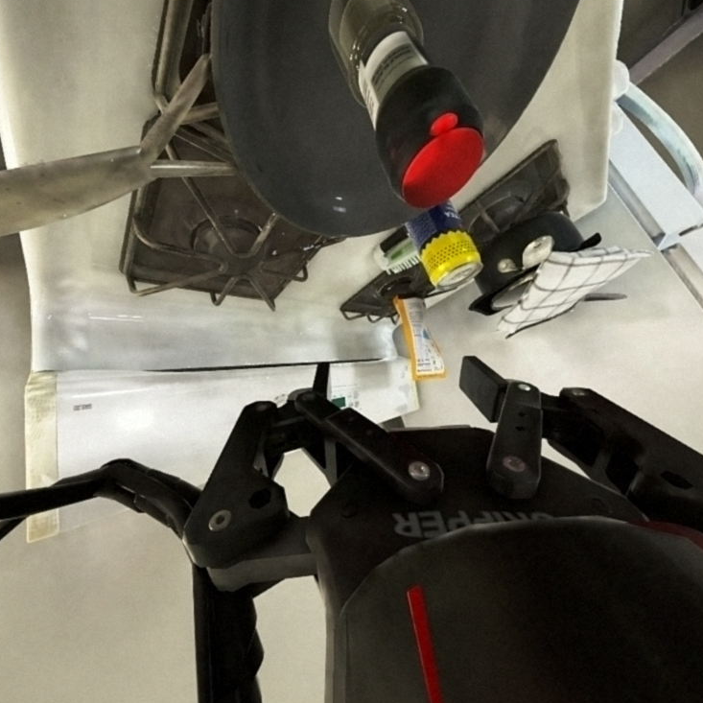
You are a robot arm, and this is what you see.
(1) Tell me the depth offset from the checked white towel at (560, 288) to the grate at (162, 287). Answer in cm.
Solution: about -7.1cm
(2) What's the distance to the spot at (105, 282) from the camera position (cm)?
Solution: about 33.2cm
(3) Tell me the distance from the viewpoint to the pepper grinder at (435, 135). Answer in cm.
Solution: about 10.5cm
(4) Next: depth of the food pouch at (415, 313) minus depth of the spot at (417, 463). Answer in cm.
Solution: about 48.2cm
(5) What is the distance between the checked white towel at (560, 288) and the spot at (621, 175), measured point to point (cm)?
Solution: about 37.0cm
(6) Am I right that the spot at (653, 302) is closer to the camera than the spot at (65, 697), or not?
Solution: no
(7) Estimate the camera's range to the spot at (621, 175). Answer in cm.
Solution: about 53.6cm
